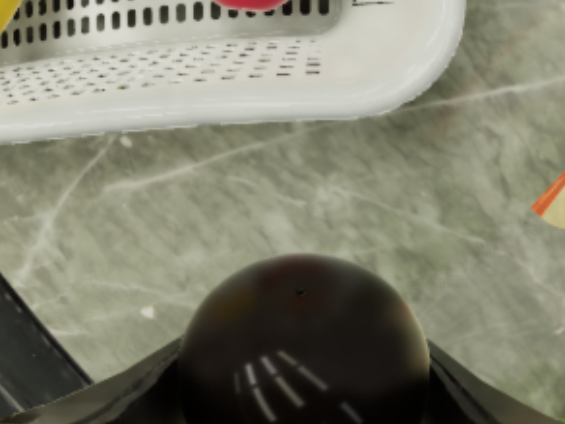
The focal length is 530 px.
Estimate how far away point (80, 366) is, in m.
0.346
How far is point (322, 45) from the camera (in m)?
0.230
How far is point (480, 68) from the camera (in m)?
0.264
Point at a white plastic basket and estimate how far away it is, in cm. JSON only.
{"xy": [428, 14], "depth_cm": 16.3}
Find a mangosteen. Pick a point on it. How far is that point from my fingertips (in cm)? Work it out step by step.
Where the fingertips would meet: pixel (306, 329), depth ≈ 14.2 cm
Mangosteen: pixel (285, 399), depth ≈ 9.9 cm
Ahead = object depth - fingertip depth = 9.9 - 14.2 = -4.3 cm
Right of the fingertips ≈ -0.4 cm
Down from the fingertips ≈ 0.9 cm
Distance = √(ahead² + right² + down²) = √((-4.3)² + (-0.4)² + 0.9²) = 4.4 cm
